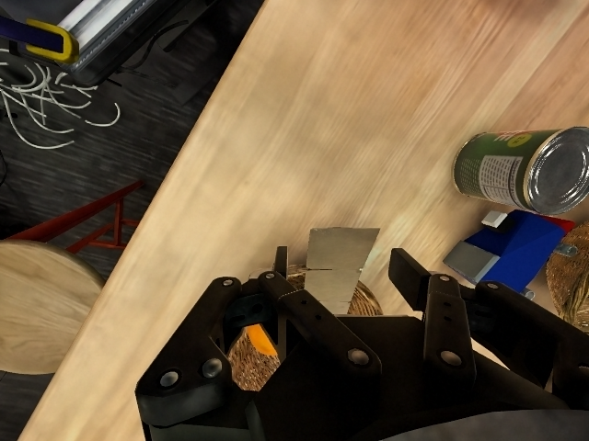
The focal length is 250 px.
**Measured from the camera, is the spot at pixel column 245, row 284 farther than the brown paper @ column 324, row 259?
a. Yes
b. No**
b. No

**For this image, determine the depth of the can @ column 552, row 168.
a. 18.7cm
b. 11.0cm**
a. 18.7cm

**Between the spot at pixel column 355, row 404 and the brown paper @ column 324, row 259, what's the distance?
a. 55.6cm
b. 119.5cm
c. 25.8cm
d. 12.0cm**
d. 12.0cm

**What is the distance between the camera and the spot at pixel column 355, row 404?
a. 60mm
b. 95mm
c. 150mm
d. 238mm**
a. 60mm

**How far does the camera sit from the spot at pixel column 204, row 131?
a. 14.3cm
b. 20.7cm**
b. 20.7cm

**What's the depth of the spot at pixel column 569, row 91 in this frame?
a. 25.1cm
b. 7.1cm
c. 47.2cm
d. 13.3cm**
a. 25.1cm

